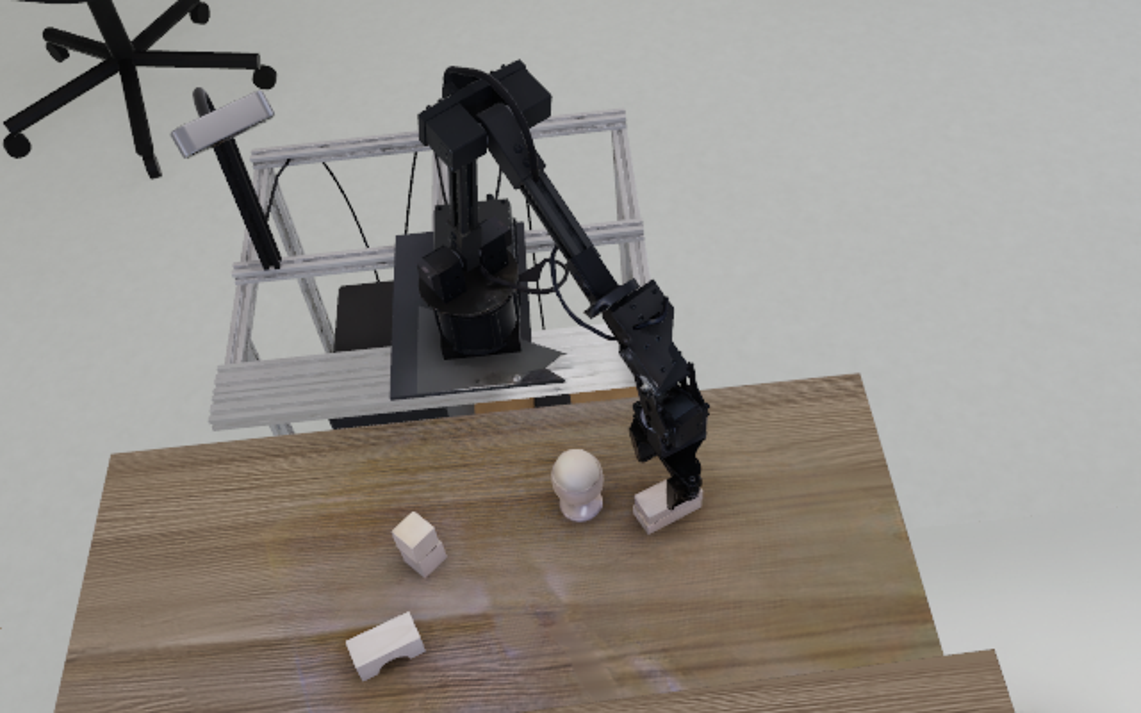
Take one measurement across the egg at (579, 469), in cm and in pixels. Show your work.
Real size ≈ 4.1 cm
Edges: (554, 469), (598, 469)
Size in pixels = 598 - 554 = 44 px
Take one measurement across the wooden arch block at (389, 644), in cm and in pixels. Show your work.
Real size ≈ 6.1 cm
Edges: (353, 662), (416, 632)
Size in pixels = sqrt((416 - 353)^2 + (662 - 632)^2) = 70 px
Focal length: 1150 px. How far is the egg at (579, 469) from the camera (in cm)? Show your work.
Distance = focal length * real size / size in pixels = 1150 * 4.1 / 44 = 107.2 cm
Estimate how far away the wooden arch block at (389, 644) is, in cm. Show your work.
Distance = focal length * real size / size in pixels = 1150 * 6.1 / 70 = 100.2 cm
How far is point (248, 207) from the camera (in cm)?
131.6
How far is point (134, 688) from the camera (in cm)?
105.4
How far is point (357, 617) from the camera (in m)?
1.081
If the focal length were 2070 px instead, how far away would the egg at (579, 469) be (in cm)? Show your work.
Distance = focal length * real size / size in pixels = 2070 * 4.1 / 44 = 192.9 cm
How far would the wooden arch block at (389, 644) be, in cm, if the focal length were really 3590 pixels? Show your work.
Distance = focal length * real size / size in pixels = 3590 * 6.1 / 70 = 312.8 cm
